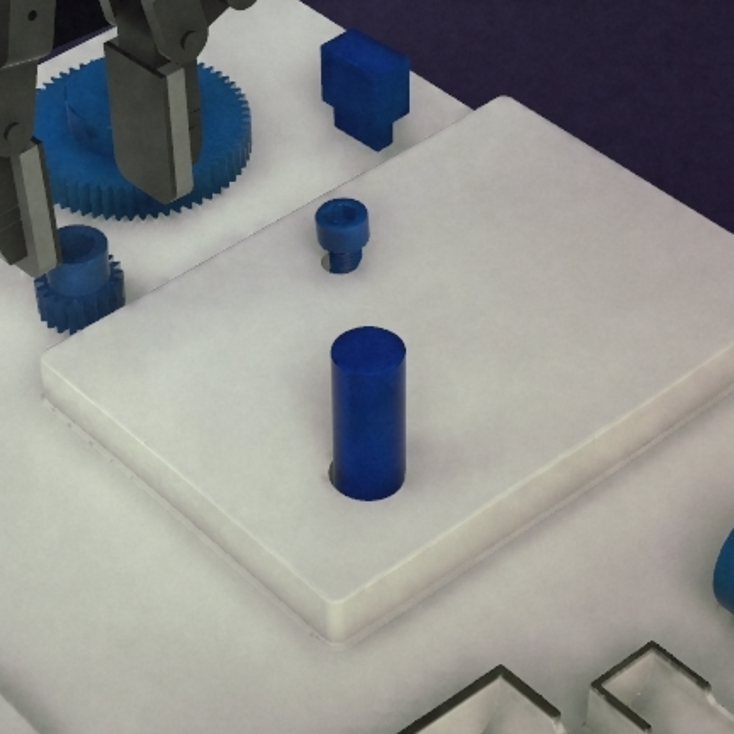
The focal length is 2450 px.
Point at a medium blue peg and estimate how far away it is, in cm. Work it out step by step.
Pixel: (374, 403)
Opposite edges: (331, 413), (405, 413)
Apparent size = 405 - 331 = 74 px
Real size ≈ 1.6 cm
Depth = focal length * real size / apparent size = 2450 * 1.6 / 74 = 53.0 cm
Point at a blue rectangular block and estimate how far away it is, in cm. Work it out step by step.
Pixel: (383, 99)
Opposite edges: (321, 64), (408, 113)
Apparent size = sqrt((408 - 321)^2 + (113 - 64)^2) = 100 px
Real size ≈ 2.6 cm
Depth = focal length * real size / apparent size = 2450 * 2.6 / 100 = 63.7 cm
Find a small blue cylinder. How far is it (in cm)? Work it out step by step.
Pixel: (342, 242)
Opposite edges: (339, 199), (347, 273)
Apparent size = sqrt((347 - 339)^2 + (273 - 199)^2) = 74 px
Real size ≈ 1.8 cm
Depth = focal length * real size / apparent size = 2450 * 1.8 / 74 = 59.6 cm
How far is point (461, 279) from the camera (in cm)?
58.4
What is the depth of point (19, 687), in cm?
51.7
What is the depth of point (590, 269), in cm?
58.3
